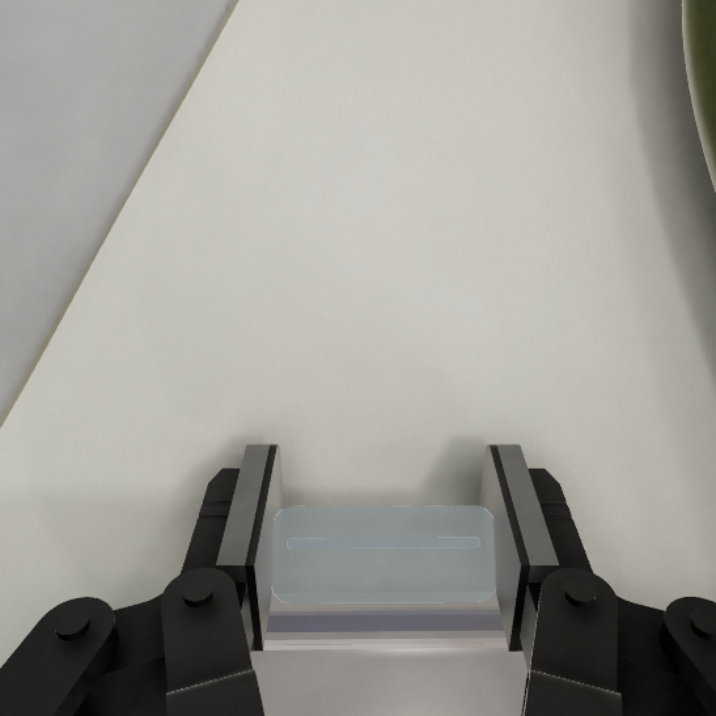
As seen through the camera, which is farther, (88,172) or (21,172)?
(88,172)

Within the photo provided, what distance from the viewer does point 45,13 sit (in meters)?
0.121

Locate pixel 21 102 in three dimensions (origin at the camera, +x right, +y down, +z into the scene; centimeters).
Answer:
(-6.0, -4.5, 12.6)

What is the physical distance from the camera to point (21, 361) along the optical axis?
0.171m

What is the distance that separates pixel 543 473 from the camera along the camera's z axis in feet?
0.494

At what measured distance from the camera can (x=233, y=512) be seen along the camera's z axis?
0.135 m

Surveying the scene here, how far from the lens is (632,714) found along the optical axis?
117mm

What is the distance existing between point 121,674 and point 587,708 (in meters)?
0.069

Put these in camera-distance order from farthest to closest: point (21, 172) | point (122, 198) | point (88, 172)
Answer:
point (122, 198)
point (88, 172)
point (21, 172)

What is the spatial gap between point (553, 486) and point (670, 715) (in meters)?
0.046

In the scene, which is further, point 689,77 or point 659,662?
point 689,77

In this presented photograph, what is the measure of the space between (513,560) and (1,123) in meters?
0.119

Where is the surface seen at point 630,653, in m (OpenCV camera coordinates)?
(0.043, 0.046, 0.113)

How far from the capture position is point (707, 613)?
0.111m

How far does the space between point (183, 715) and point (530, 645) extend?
0.060m

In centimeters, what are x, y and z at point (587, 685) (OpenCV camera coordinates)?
(3.1, 4.5, 9.8)

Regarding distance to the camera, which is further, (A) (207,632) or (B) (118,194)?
(B) (118,194)

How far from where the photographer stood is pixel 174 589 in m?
0.118

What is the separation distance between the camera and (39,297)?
0.164 meters

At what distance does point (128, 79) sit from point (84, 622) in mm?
111

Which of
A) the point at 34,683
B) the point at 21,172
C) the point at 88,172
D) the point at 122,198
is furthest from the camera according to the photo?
the point at 122,198

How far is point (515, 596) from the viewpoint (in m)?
0.128

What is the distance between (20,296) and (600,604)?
131 mm
